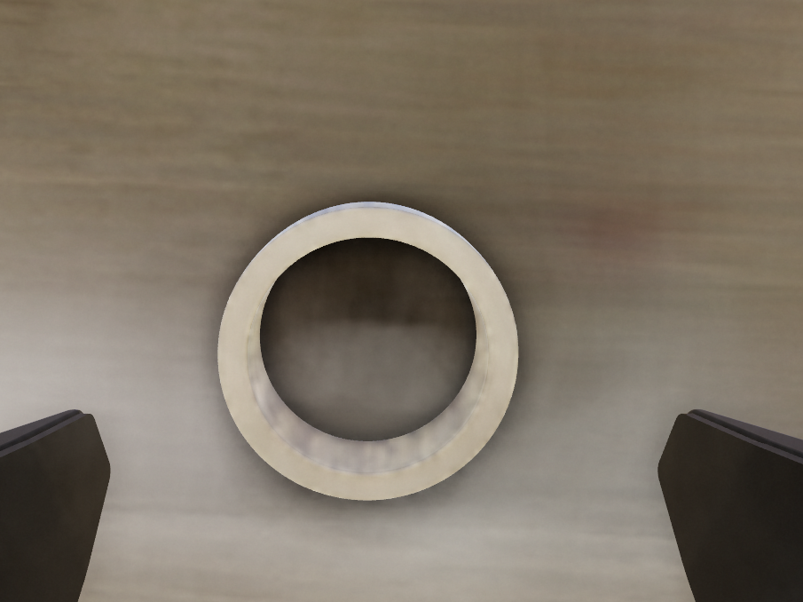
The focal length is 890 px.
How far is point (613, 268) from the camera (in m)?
0.13
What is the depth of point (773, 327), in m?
0.13
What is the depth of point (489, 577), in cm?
14.1
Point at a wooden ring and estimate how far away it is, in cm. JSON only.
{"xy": [324, 474], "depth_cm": 12.2}
